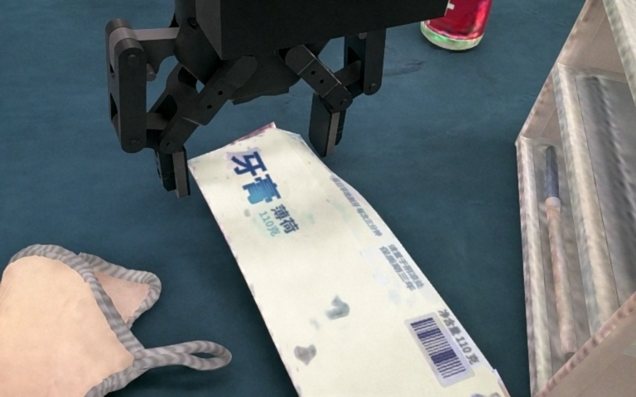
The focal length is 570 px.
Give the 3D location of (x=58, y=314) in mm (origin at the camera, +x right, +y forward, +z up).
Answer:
(-112, 247, -50)

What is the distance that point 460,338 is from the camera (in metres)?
0.276

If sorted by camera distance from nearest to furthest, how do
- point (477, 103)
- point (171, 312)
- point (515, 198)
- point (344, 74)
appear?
point (171, 312)
point (344, 74)
point (515, 198)
point (477, 103)

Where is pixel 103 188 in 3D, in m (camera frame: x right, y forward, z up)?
(-0.131, 0.349, 0.006)

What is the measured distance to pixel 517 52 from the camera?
50.9 cm

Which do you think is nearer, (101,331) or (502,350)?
(101,331)

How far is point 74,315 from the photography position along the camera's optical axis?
24.6cm

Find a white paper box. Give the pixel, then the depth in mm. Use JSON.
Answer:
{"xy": [347, 316], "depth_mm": 273}

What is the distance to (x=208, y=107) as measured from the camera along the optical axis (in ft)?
0.916

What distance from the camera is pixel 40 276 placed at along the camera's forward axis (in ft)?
0.859

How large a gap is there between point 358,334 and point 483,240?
0.125 meters

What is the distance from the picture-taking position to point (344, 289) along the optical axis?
11.11 inches

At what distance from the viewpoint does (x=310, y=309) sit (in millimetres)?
275

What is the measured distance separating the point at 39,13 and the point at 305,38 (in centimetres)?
36.7

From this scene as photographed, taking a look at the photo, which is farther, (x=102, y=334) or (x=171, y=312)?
(x=171, y=312)

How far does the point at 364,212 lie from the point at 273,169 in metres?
0.058

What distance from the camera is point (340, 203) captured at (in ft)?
1.052

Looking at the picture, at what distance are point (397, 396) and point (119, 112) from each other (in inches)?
7.04
